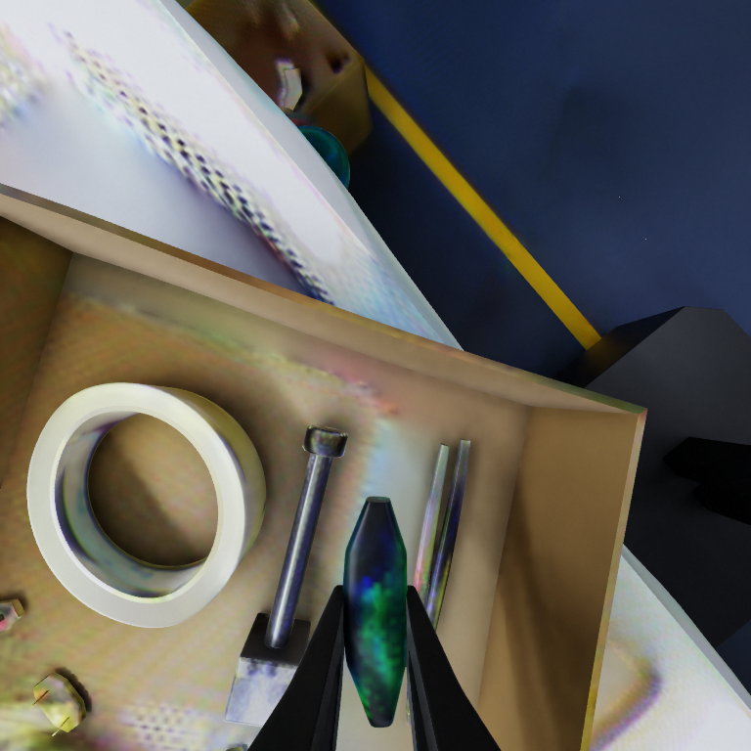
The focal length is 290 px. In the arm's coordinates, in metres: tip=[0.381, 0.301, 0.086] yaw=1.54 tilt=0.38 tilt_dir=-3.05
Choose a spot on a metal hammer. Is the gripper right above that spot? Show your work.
Metal hammer: at (257, 667)
Where the gripper would land: (380, 523)
Gap right in the image ≈ -0.050 m
Gap up in the image ≈ -0.045 m
Image right, in the arm's axes = (cos(yaw), sin(yaw)) = (cos(1.54), sin(1.54)) = (0.031, 1.000)
Image up, in the arm's axes = (-sin(yaw), cos(yaw)) = (-1.000, 0.031)
Move = gap right × image right + gap up × image up = -0.050 × (0.031, 1.000) + (-0.045) × (-1.000, 0.031) = (0.043, -0.051) m
Target = tip + move = (0.381, 0.301) + (0.043, -0.051) = (0.424, 0.250) m
Length of the move = √(0.043² + (-0.051)²) = 0.067 m
Lined up (within 0.02 m)? 0.067 ≥ 0.02, so no
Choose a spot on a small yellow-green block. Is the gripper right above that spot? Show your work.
Small yellow-green block: at (62, 698)
Where the gripper would land: (380, 523)
Gap right in the image ≈ -0.146 m
Gap up in the image ≈ -0.072 m
Image right, in the arm's axes = (cos(yaw), sin(yaw)) = (cos(1.54), sin(1.54)) = (0.031, 1.000)
Image up, in the arm's axes = (-sin(yaw), cos(yaw)) = (-1.000, 0.031)
Move = gap right × image right + gap up × image up = -0.146 × (0.031, 1.000) + (-0.072) × (-1.000, 0.031) = (0.067, -0.148) m
Target = tip + move = (0.381, 0.301) + (0.067, -0.148) = (0.448, 0.153) m
Length of the move = √(0.067² + (-0.148)²) = 0.162 m
Lined up (within 0.02 m)? 0.162 ≥ 0.02, so no
